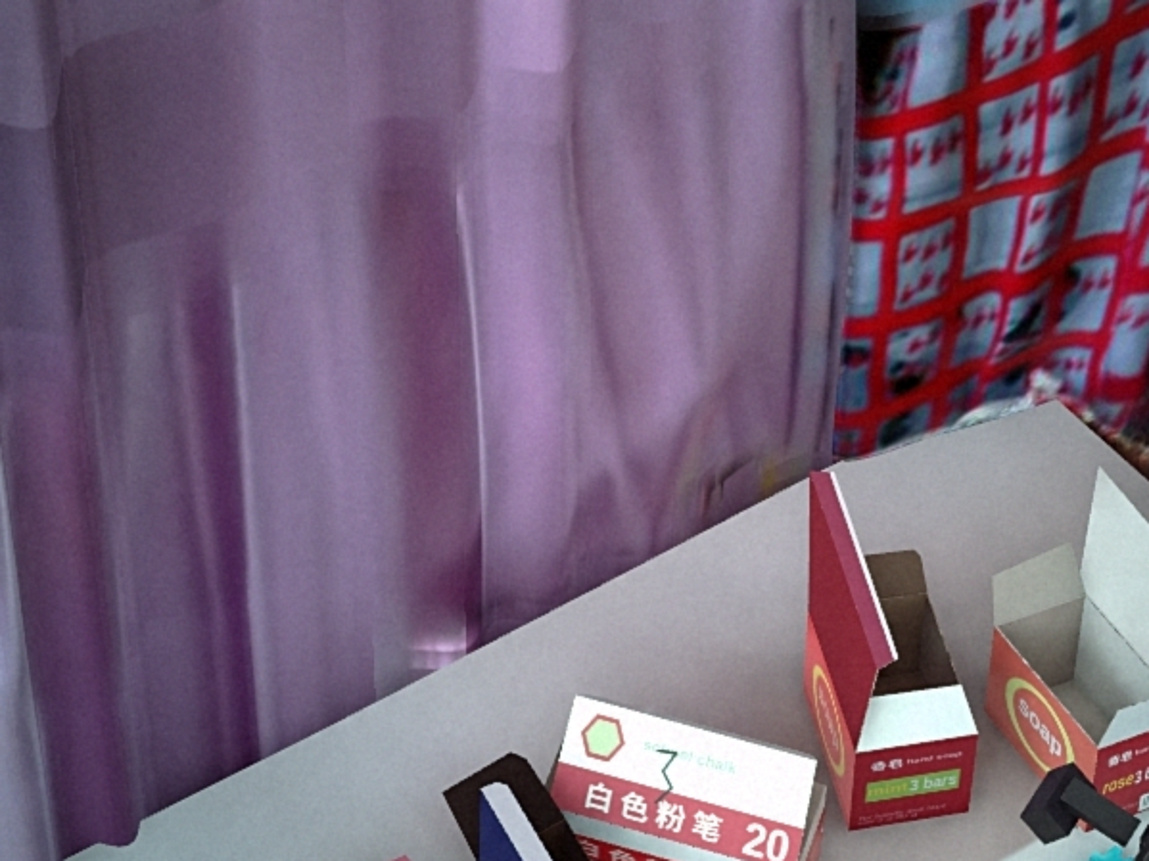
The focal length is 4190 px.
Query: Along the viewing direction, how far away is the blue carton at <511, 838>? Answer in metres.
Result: Roughly 2.56 m from the viewpoint.
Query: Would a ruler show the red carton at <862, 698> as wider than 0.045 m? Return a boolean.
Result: true
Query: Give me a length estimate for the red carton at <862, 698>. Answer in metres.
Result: About 0.24 m, I think.
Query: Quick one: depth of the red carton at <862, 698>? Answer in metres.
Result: 2.67 m, roughly.
